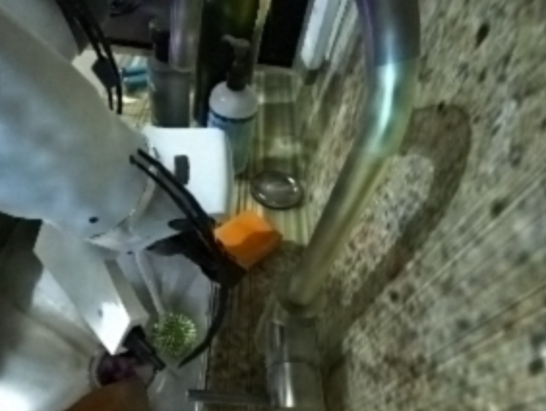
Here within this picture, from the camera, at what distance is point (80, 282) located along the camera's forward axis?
9.80 inches

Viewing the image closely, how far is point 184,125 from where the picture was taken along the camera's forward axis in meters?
0.57

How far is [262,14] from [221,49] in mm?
70

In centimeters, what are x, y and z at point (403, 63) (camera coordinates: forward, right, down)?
(17.8, 5.4, -5.9)

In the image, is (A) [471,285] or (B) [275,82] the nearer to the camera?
(A) [471,285]

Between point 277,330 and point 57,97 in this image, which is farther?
point 277,330

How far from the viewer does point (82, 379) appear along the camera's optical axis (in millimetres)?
426

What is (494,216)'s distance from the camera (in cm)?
18.8

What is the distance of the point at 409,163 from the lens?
0.28m

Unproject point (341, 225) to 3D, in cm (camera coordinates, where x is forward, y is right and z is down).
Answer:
(23.3, 4.1, 1.6)

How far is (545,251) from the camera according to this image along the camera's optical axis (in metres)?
0.16

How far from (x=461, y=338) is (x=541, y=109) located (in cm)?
10.9

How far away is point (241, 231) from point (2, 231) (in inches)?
17.85

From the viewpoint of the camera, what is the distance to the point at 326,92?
0.54 meters

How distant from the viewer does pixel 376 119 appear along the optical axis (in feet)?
0.62

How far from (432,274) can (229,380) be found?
228 mm
